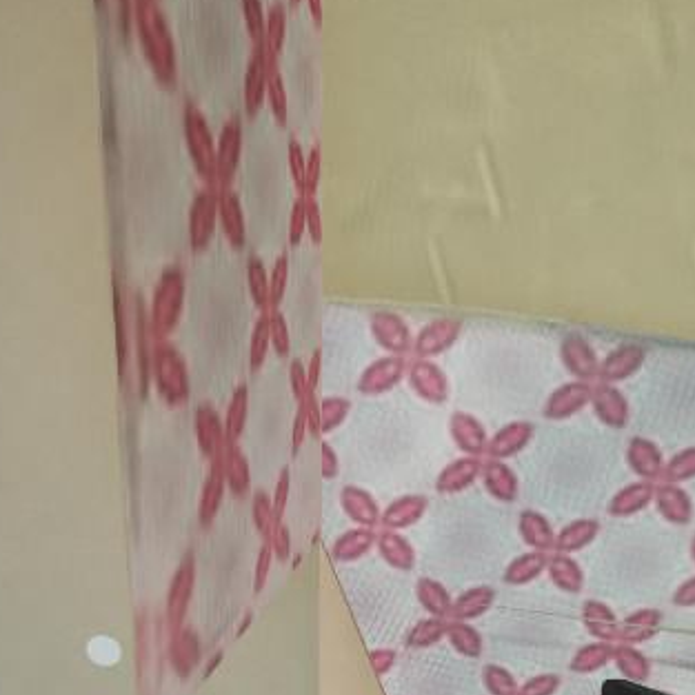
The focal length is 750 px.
Point (482, 456) and point (167, 152): which of them is farther from the lens?
Point (482, 456).

Point (240, 103) and point (156, 498): which of them is farther from the lens?
Point (240, 103).

Point (105, 160) and point (343, 391): which of them is farther from the lens?
Point (343, 391).

